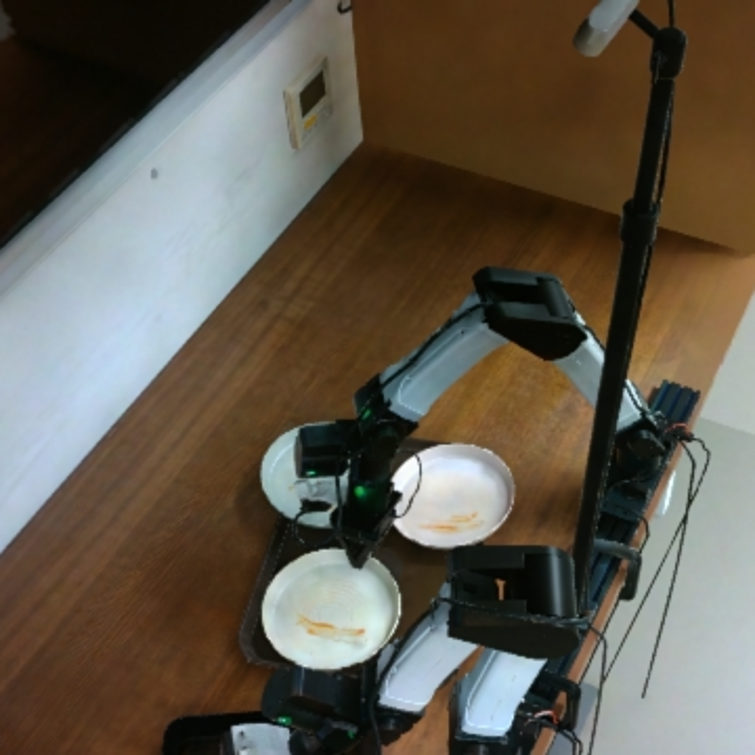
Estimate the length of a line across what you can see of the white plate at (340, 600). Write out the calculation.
Physical size ≈ 18.5 cm
Edges: (262, 610), (400, 610)
Apparent size = 400 - 262 = 138 px
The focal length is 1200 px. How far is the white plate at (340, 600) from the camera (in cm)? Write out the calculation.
Depth = focal length * physical size / apparent size = 1200 * 18.5 / 138 = 160.9 cm
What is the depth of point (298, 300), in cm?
204.0
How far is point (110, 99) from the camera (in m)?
1.666
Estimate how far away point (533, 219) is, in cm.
217.0
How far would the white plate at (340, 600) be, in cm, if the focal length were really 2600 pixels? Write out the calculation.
Depth = focal length * physical size / apparent size = 2600 * 18.5 / 138 = 348.6 cm
